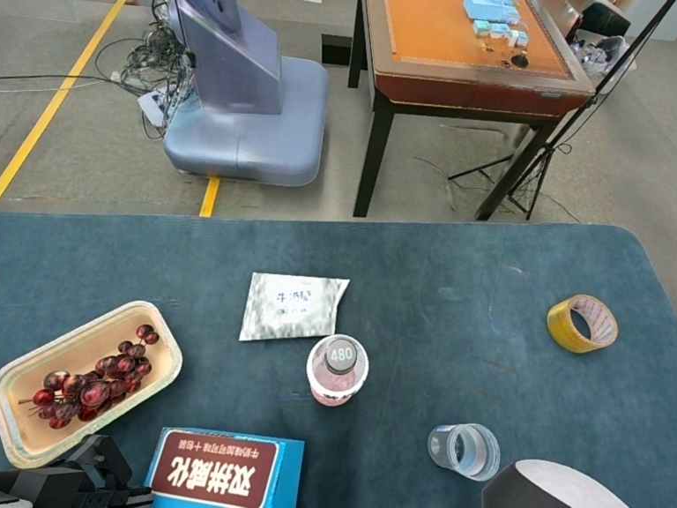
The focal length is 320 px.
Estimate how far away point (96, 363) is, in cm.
42.6
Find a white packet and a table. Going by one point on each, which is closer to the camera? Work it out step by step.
White packet: pixel (287, 299), depth ≈ 49.2 cm
Table: pixel (414, 59), depth ≈ 92.3 cm
Compare the depths: 49.2 < 92.3
Closer to the camera: white packet
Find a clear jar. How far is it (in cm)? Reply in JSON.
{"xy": [472, 457], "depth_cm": 41.5}
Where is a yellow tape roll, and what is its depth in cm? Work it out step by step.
Position in the image: (558, 324)
Opposite edges: (553, 338), (610, 311)
Size in the image = √((610 − 553)² + (338 − 311)²) = 63 px
True size ≈ 10.5 cm
Depth = focal length × true size ÷ size in the image = 320 × 10.5 ÷ 63 = 53.3 cm
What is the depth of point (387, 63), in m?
0.89
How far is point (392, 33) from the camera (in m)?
0.97
